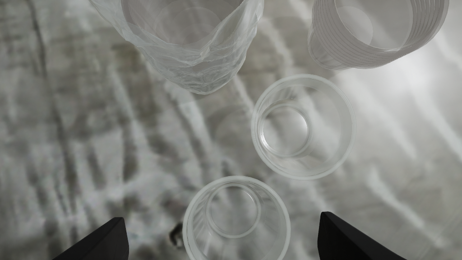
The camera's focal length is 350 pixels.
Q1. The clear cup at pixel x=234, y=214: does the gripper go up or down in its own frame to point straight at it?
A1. It's down.

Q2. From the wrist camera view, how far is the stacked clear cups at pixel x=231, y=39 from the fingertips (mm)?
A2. Looks like 59 mm.

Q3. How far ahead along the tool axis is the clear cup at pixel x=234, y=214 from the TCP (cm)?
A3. It's 6.8 cm.

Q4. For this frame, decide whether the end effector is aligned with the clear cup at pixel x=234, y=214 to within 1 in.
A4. no

